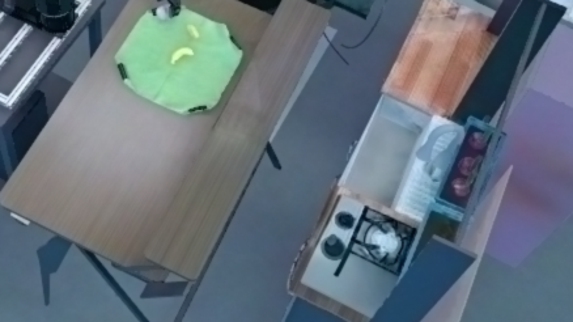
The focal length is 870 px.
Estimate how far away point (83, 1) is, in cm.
232.6
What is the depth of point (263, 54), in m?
2.097
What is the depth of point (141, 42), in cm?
224.2
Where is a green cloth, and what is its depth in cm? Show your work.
Pixel: (179, 84)
Opposite edges: (129, 33), (227, 82)
Apparent size = sqrt((227 - 129)^2 + (82 - 33)^2) = 110 px
Actual size: about 28.7 cm
Distance = focal length * actual size / apparent size = 870 * 28.7 / 110 = 227.0 cm
